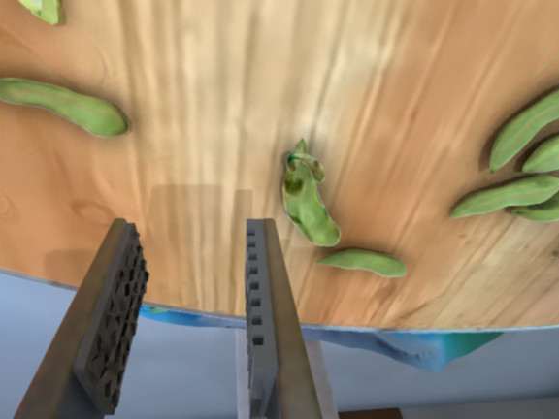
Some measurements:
[request] left or right for the green pod located at [98, 121]
Format: JSON
[reply] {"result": "left"}
[request] whats the distance gripper tips -> the surface at [512, 190]
Use millimetres. Format: JSON
[reply] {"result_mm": 129}
[request] Give me the depth of the surface at [356, 73]. Use millimetres. Format: JSON
[reply] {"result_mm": 110}
[request] From the tips of the fingers, how far forward along the approach axis is the green pod located at [98, 121]? Use millimetres. Format: JSON
[reply] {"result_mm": 39}
[request] Give me the side offset to the surface at [338, 185], measured from the fingertips. Use millimetres. Format: JSON Count right as positive.
[reply] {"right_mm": 55}
[request] Which side would I find the surface at [356, 73] on relative to my fingers, left or right? Format: JSON
[reply] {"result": "right"}
